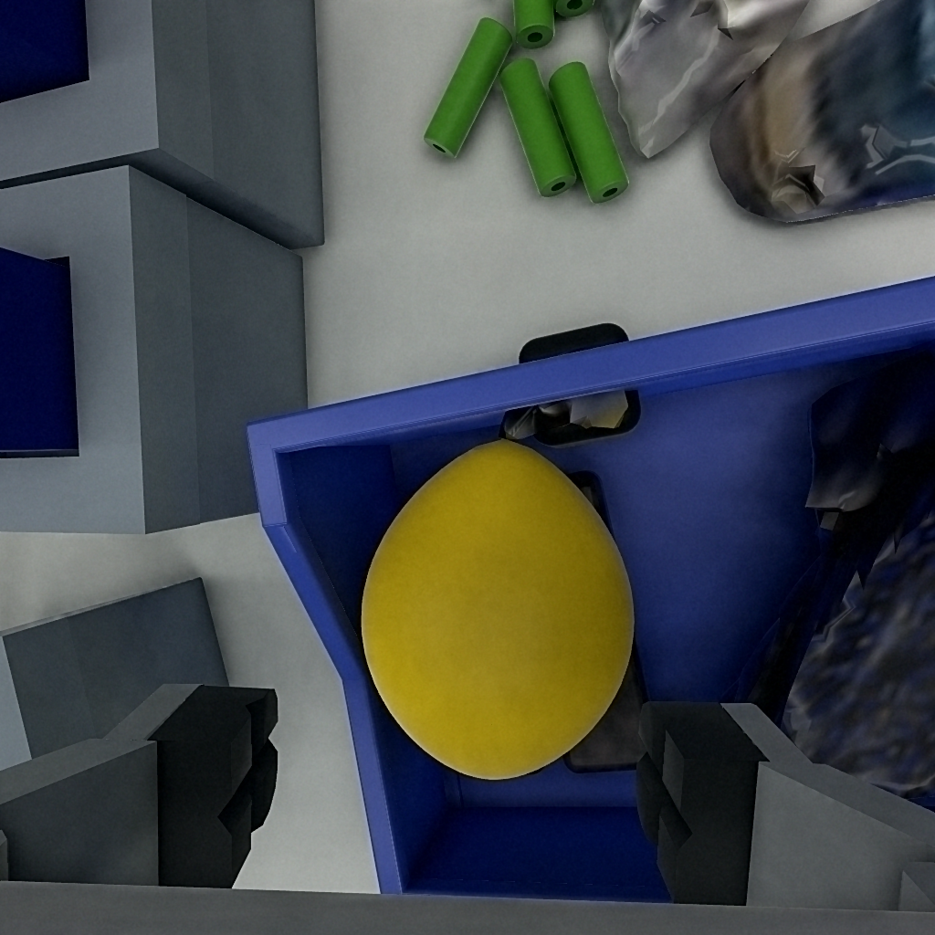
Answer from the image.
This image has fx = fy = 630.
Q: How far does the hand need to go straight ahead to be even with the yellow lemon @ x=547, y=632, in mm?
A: 41
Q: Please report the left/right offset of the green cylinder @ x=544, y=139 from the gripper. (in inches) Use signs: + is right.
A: 1.0
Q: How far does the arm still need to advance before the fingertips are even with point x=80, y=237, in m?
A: 0.080
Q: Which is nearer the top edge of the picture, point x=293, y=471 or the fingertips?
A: point x=293, y=471
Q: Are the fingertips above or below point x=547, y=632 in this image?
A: below
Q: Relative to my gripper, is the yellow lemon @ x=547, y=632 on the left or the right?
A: right
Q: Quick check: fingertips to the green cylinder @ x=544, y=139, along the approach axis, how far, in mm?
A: 117
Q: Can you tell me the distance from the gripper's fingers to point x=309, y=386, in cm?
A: 17.0
